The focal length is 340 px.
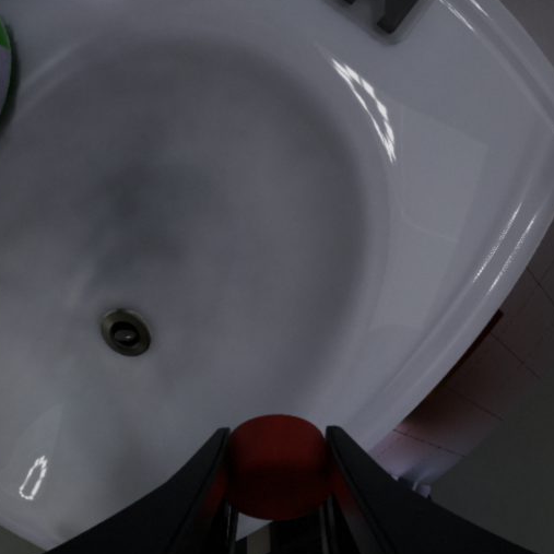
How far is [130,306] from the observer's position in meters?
0.354

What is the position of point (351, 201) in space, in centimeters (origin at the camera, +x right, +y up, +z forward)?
(4.5, 4.5, 19.8)

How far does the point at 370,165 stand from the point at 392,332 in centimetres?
10.9

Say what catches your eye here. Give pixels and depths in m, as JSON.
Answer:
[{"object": "sink drain stopper", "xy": [130, 338], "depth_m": 0.357}]

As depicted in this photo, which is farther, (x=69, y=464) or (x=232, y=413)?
(x=69, y=464)

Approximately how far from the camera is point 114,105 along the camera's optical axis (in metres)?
0.187

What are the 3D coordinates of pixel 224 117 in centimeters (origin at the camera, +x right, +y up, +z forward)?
(-3.4, 10.3, 20.3)

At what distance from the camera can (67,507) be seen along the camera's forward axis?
347 mm

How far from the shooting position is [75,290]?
1.076 feet

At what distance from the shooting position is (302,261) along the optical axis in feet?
0.829

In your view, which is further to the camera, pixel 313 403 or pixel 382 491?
pixel 313 403

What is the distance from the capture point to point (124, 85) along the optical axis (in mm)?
174

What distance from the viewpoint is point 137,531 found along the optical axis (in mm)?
39

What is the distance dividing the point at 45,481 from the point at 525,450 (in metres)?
1.887

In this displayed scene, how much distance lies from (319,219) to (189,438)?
282 millimetres

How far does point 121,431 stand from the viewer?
39.4 centimetres

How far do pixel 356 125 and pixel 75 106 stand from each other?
174 mm

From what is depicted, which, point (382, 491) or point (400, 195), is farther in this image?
point (400, 195)
